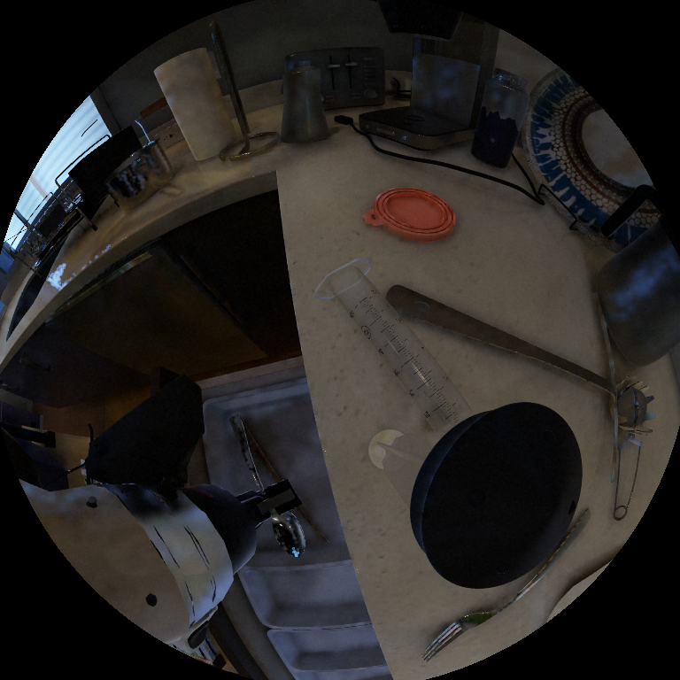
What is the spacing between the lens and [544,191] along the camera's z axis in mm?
254

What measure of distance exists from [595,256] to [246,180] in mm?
578

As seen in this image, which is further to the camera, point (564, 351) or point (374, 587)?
point (564, 351)

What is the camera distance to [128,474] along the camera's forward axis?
10.0 cm

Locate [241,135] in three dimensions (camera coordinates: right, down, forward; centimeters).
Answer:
(-25.2, -52.0, 42.3)

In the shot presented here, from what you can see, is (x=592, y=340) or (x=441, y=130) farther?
(x=441, y=130)

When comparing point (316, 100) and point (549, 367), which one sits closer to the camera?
point (549, 367)

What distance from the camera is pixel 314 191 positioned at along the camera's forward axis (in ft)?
0.885

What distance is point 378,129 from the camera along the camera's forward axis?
0.316 metres

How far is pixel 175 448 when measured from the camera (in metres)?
0.108

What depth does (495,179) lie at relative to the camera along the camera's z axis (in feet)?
0.755

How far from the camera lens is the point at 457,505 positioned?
0.067 ft

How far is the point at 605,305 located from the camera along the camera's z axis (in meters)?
0.161

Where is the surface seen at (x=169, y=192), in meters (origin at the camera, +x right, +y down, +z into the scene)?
(-0.347, -0.300, 0.340)

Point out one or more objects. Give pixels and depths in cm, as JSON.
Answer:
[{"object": "jug", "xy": [609, 291], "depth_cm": 15.2}, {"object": "dark brown panel", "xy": [178, 316], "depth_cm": 58.4}, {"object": "coral round silicone lid", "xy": [396, 215], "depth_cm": 23.5}, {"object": "grey tapered container", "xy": [295, 85], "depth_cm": 24.4}]

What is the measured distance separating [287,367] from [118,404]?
174.9 centimetres

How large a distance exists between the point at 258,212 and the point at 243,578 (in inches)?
23.47

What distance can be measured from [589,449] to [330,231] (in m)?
0.351
